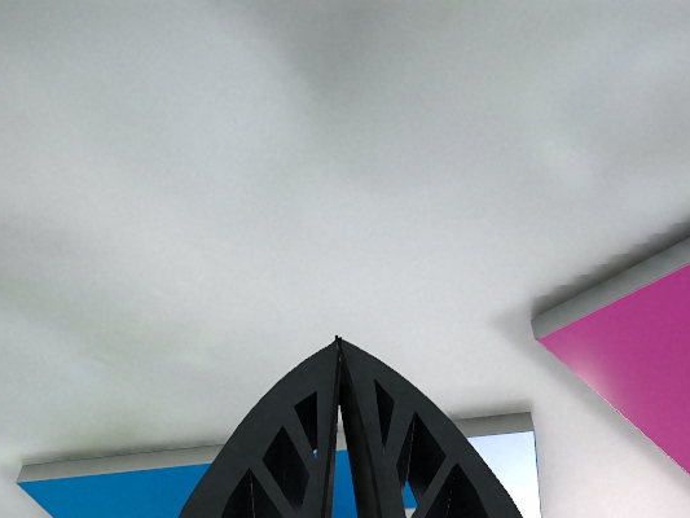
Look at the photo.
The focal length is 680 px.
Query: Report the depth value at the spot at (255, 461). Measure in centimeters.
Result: 11.1 cm
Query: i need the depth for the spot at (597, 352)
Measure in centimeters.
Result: 20.0 cm
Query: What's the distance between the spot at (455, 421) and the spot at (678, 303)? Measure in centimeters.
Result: 8.5 cm
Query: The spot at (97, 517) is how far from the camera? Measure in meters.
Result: 0.277 m
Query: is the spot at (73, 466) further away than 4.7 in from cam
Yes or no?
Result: yes
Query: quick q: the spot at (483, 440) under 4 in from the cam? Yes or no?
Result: no
